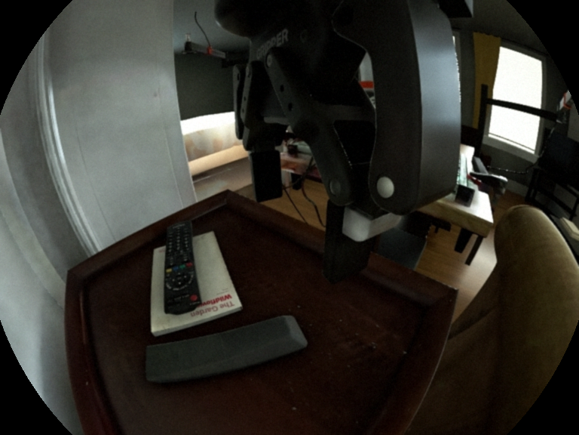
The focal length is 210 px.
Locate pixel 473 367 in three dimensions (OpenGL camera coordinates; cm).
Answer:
(44.6, -36.2, -27.7)

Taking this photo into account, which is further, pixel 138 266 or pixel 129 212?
pixel 129 212

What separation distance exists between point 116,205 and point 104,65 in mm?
915

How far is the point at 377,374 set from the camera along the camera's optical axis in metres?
0.16

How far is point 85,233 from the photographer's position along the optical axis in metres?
0.85

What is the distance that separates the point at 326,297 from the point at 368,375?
114 mm

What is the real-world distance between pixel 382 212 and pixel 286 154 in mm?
633

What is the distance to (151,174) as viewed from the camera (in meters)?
1.21

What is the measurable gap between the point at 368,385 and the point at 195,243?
1.105 feet

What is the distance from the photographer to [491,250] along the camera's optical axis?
111.5 centimetres

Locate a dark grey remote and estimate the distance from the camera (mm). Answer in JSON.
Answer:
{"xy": [200, 352], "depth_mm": 170}

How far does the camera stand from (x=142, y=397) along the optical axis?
4.99 inches

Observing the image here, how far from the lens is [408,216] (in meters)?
1.41

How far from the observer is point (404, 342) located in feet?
0.60

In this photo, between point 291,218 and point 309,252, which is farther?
point 291,218

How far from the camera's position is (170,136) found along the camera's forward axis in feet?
3.99

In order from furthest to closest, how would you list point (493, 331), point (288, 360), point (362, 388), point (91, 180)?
1. point (91, 180)
2. point (493, 331)
3. point (288, 360)
4. point (362, 388)

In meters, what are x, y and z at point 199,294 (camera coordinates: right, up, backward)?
(-0.108, -0.092, -0.226)

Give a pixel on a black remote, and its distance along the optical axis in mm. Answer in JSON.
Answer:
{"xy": [176, 259], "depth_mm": 279}
